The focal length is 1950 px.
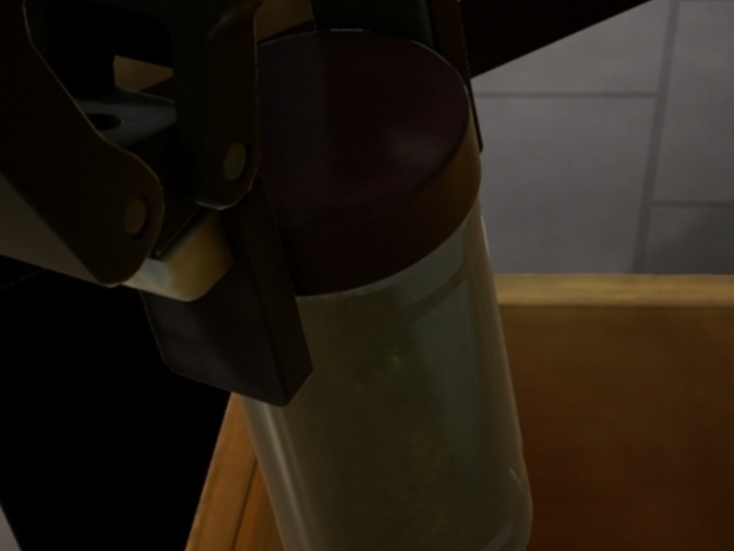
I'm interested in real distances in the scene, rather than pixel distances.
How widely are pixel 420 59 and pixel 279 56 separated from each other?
21 mm

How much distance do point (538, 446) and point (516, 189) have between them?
1154 millimetres

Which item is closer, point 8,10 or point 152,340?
point 8,10

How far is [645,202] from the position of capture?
161.6 cm

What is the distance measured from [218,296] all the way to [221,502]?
0.570ft

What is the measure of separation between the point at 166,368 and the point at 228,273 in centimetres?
40.9

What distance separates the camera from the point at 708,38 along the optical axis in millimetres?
1765

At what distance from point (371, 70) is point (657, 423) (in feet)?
0.799

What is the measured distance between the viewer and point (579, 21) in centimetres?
63.7

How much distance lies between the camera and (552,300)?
0.473 m

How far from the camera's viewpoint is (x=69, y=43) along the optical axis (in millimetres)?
237

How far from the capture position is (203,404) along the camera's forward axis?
26.46 inches

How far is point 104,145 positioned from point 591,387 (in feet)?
0.968

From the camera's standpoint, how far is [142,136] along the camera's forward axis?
8.95 inches

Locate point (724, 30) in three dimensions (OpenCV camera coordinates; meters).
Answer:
(0.327, -0.224, 1.771)

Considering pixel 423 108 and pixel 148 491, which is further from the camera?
pixel 148 491

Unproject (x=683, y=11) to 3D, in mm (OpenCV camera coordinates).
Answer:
(294, -245, 1801)

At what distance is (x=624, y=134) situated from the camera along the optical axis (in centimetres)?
168.4

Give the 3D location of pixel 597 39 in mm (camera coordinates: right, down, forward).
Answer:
(212, -217, 1790)

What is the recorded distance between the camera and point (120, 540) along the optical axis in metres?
0.693

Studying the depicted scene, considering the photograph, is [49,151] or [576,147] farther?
[576,147]

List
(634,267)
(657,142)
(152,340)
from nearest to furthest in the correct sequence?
(152,340), (634,267), (657,142)

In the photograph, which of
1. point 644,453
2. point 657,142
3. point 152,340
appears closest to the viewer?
point 644,453
